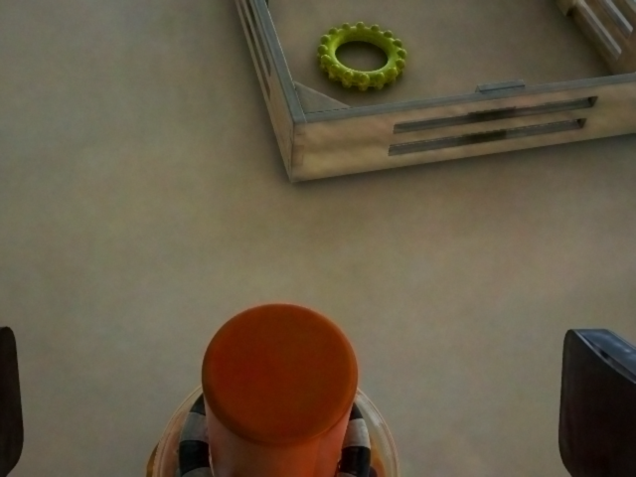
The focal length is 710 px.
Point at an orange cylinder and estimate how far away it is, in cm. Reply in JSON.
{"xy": [287, 404], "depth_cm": 17.2}
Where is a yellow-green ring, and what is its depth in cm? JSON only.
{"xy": [327, 64], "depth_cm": 52.3}
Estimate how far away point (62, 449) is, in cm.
35.5
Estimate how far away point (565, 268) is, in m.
0.444
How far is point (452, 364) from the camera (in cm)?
39.9
